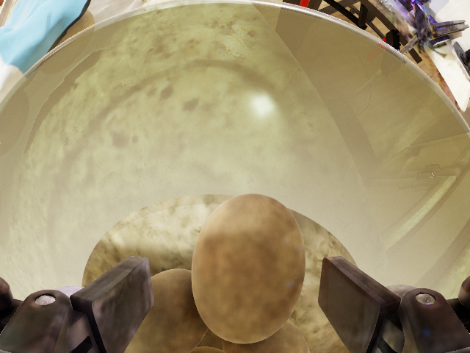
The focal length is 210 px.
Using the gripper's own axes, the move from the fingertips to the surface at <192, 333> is 2.2 cm left, 3.8 cm down and 0.9 cm forward.
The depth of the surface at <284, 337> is 8.8 cm.
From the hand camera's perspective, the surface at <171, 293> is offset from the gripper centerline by 1.5 cm down.
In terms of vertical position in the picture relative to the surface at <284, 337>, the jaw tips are further up.
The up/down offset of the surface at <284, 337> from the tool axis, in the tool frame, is 4.7 cm down.
